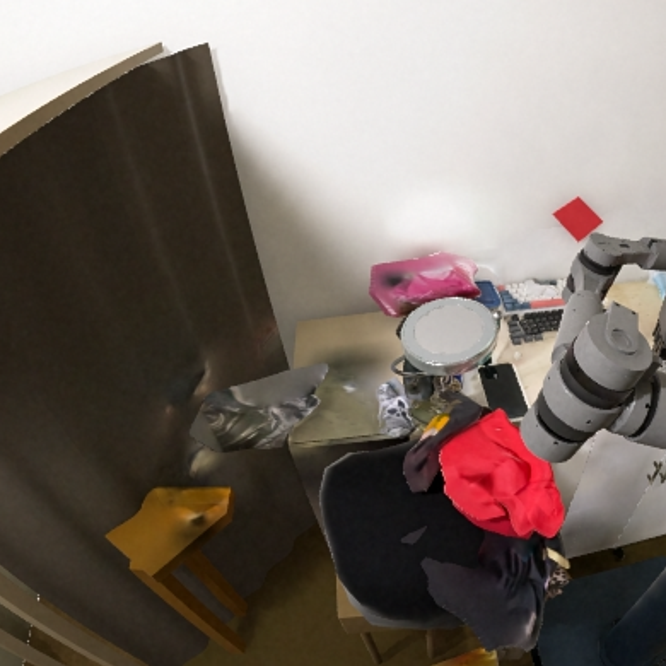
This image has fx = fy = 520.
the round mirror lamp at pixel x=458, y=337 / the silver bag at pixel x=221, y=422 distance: 56.4 cm.
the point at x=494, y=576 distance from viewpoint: 74.0 cm.
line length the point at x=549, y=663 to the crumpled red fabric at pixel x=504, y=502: 83.0 cm.
